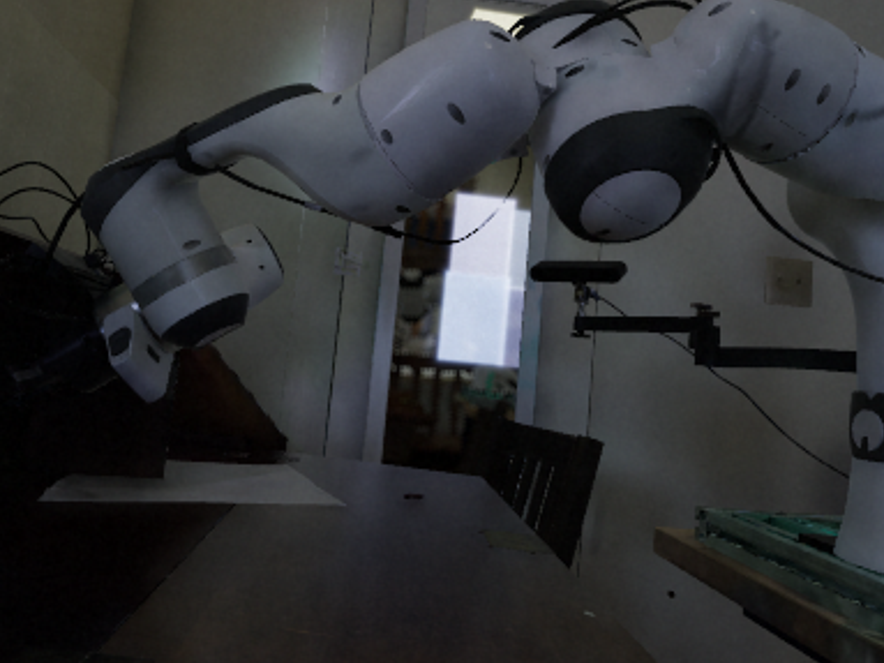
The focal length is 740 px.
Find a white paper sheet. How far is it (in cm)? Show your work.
Location: (206, 486)
Edge pixels: (60, 479), (313, 483)
Apparent size = sqrt((313 - 60)**2 + (483 - 479)**2) = 253 px
Physical size ~ 28.8 cm
Distance from the camera = focal length * physical size / apparent size = 740 * 28.8 / 253 = 84.2 cm
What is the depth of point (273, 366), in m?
1.697
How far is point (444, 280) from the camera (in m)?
1.719
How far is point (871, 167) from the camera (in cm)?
55.6
